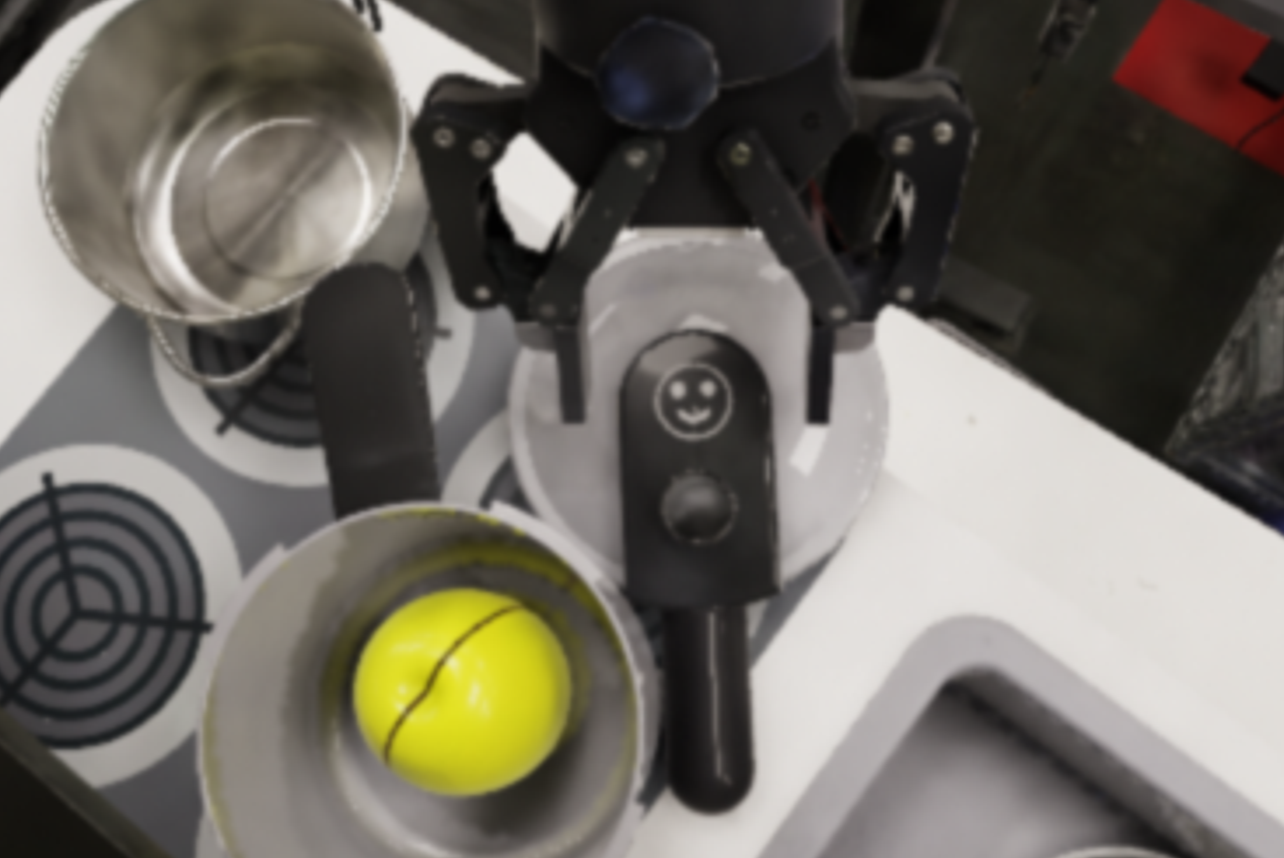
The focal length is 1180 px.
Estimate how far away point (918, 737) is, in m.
0.454
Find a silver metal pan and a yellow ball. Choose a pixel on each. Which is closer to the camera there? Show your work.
Silver metal pan: at (229, 180), depth ≈ 43.4 cm
Yellow ball: at (523, 709), depth ≈ 33.9 cm
Compare the depths: 33.9 < 43.4
Closer: yellow ball
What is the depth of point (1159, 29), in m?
1.895
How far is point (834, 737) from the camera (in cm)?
38.8
